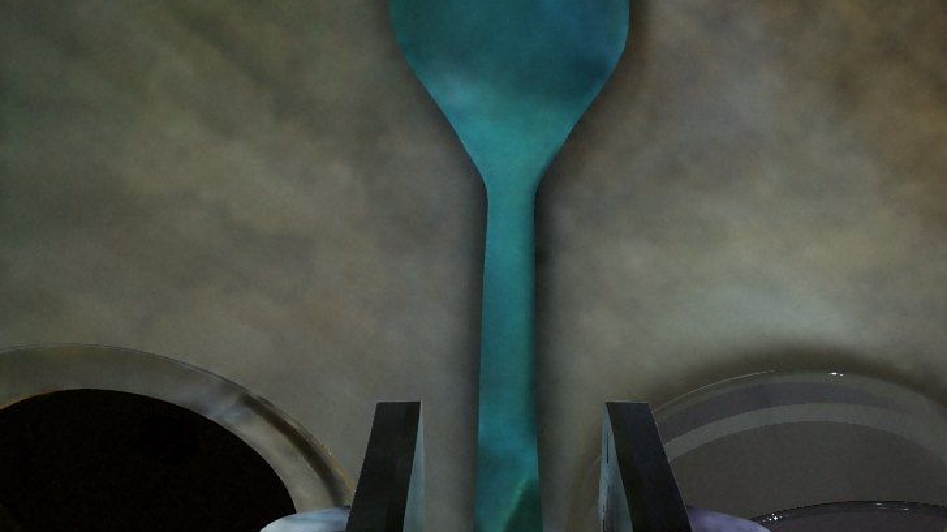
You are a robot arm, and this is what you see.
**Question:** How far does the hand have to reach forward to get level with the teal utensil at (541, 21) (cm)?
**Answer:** 3 centimetres in the pointing direction.

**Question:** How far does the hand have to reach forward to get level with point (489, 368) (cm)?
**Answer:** 4 centimetres in the pointing direction.

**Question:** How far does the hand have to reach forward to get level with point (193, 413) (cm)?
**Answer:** 9 centimetres in the pointing direction.

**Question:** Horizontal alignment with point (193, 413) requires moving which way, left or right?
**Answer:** Left, I think.

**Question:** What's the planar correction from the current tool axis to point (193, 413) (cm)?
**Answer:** Move 8 centimetres to the left and 4 centimetres down.

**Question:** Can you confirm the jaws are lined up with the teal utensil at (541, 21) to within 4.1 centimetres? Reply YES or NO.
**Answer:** NO.

